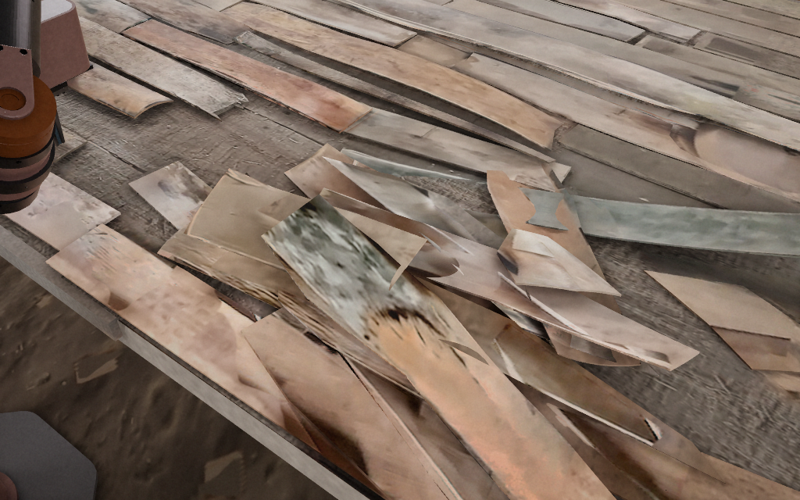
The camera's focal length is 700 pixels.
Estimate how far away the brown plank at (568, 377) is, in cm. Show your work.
Actual size ≈ 4.2 cm
Endpoints: (554, 399), (578, 364)
Size in the image = √((578 − 554)² + (399 − 364)²) = 42 px
Depth = focal length × actual size ÷ size in the image = 700 × 4.2 ÷ 42 = 70.0 cm
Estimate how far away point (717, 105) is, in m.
1.061
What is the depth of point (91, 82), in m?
1.114
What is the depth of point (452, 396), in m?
0.670
